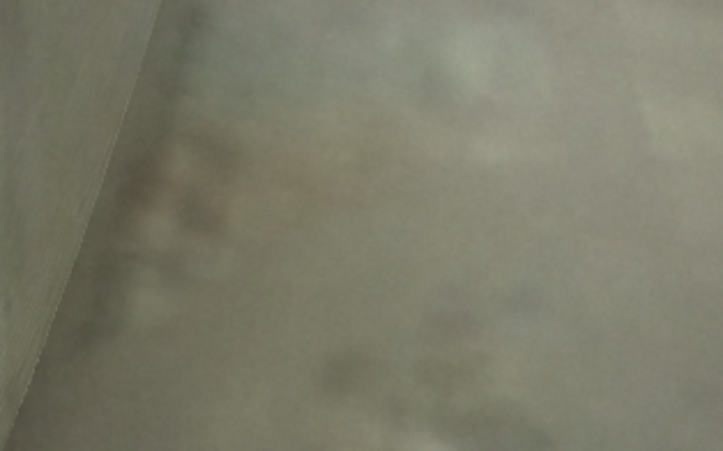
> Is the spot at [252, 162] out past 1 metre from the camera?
yes
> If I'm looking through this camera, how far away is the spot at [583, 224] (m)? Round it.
1.7
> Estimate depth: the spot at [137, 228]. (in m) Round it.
1.7
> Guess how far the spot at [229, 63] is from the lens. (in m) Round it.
1.7
